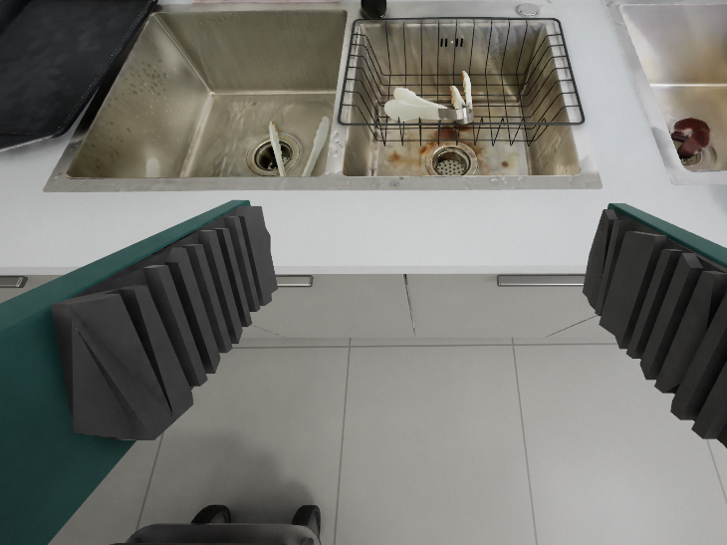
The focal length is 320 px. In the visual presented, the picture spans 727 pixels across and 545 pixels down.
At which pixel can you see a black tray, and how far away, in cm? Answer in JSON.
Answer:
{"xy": [2, 90], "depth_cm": 61.9}

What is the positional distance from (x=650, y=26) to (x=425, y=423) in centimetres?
120.1

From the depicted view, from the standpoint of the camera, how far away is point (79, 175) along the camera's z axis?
0.551 meters

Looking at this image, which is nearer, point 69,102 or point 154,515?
point 69,102

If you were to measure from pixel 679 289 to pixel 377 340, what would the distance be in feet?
3.928

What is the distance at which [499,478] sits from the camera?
993 mm

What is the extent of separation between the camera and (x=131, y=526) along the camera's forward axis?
1.192m

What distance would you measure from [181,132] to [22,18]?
31.1cm

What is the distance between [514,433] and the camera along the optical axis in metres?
1.019

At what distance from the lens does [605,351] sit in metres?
1.026

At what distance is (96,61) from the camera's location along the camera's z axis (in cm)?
60.9

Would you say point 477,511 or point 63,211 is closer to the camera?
point 63,211

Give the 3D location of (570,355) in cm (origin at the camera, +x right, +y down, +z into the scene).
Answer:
(76.7, 29.6, 104.9)

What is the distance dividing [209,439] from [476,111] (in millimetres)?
1298

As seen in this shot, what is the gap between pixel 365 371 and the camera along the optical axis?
118.8 centimetres

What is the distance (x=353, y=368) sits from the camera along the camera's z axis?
3.941 feet

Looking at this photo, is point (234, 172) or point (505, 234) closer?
point (505, 234)

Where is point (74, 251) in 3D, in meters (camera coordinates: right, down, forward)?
(-0.346, -0.032, 0.484)
